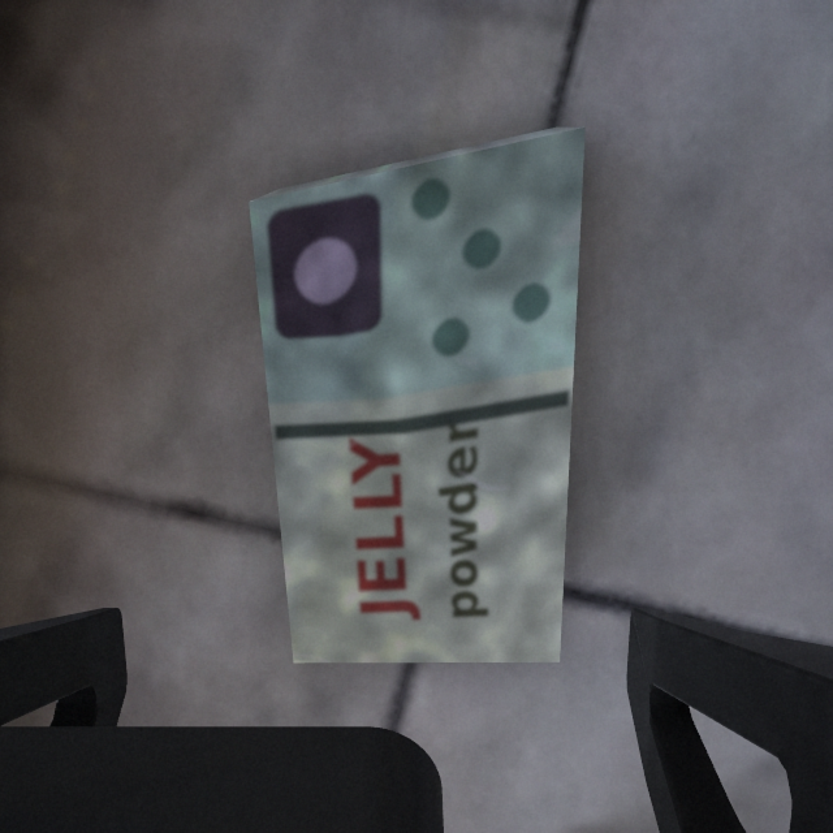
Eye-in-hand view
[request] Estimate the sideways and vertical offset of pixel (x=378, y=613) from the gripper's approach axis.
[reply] Left by 0.2 centimetres, down by 2.2 centimetres
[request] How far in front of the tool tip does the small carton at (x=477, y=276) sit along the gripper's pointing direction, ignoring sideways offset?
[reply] 5.4 centimetres
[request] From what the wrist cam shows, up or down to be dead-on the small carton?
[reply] Up
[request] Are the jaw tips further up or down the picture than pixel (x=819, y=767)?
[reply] Up
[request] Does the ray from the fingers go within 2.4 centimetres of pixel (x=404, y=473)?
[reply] Yes
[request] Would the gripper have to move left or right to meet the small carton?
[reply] Right
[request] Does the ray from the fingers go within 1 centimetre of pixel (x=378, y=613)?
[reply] No
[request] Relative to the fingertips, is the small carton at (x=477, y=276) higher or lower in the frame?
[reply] Higher
